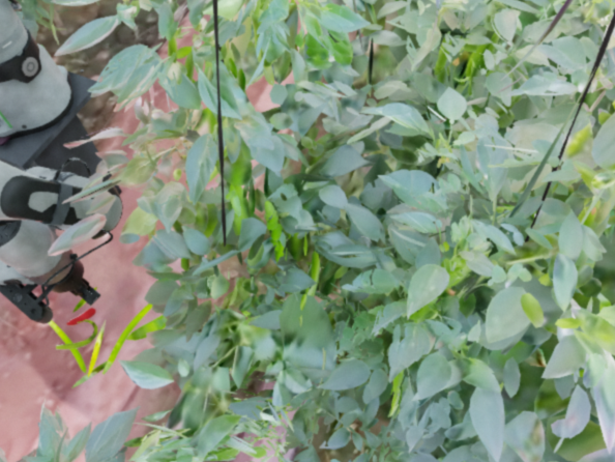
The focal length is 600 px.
From where the picture was taken, the spot at pixel x=344, y=163 is about 75.8 cm away.
The depth of the long green pepper near x=129, y=326 minus the depth of the green pepper plant near x=301, y=363 comes out to 48.6 cm.
The camera sees the spot at pixel x=405, y=162 at a depth of 97.6 cm.
From the lens, the spot at pixel x=290, y=23 is about 81.6 cm away.
The distance between the lens and the spot at pixel x=420, y=16 is 79.6 cm.
The vector from the green pepper plant near x=301, y=363 to the long green pepper near x=129, y=326 has a length of 60.7 cm.
Measured from the camera, the closer of the spot at pixel x=231, y=247 and the spot at pixel x=253, y=192 is the spot at pixel x=253, y=192.
